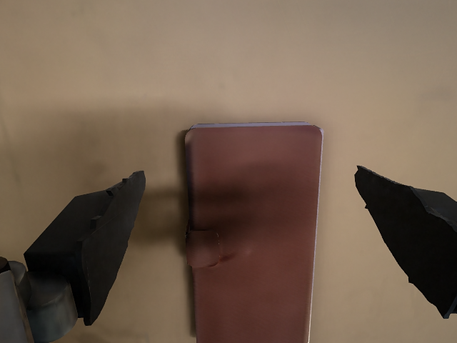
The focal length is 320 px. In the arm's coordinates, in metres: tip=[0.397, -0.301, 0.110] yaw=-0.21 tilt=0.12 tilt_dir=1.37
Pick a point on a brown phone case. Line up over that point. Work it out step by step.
Brown phone case: pixel (236, 302)
Spot straight below the gripper: (241, 141)
Gap right in the picture ≈ -0.002 m
Gap up in the picture ≈ -0.115 m
Picture right, in the arm's axes = (cos(yaw), sin(yaw)) = (cos(-0.21), sin(-0.21)) = (0.978, -0.208)
Picture up, in the arm's axes = (-sin(yaw), cos(yaw)) = (0.208, 0.978)
Move = gap right × picture right + gap up × picture up = -0.002 × (0.978, -0.208) + (-0.115) × (0.208, 0.978) = (-0.026, -0.112) m
Target = tip + move = (0.397, -0.301) + (-0.026, -0.112) = (0.371, -0.413) m
Length of the move = √((-0.026)² + (-0.112)²) = 0.115 m
Lined up before moving (within 0.02 m)? 0.115 ≥ 0.02, so no
